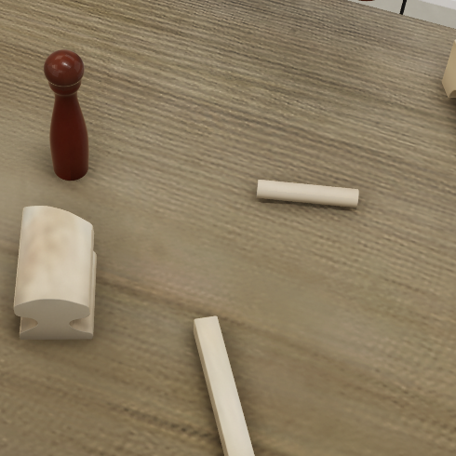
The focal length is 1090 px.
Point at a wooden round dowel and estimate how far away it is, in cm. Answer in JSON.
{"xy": [301, 190], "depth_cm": 51.8}
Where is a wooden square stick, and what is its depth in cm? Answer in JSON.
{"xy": [229, 415], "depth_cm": 44.2}
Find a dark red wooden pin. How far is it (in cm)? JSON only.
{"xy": [67, 107], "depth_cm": 49.2}
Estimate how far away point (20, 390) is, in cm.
45.7
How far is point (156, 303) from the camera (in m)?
0.49
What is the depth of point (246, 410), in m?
0.46
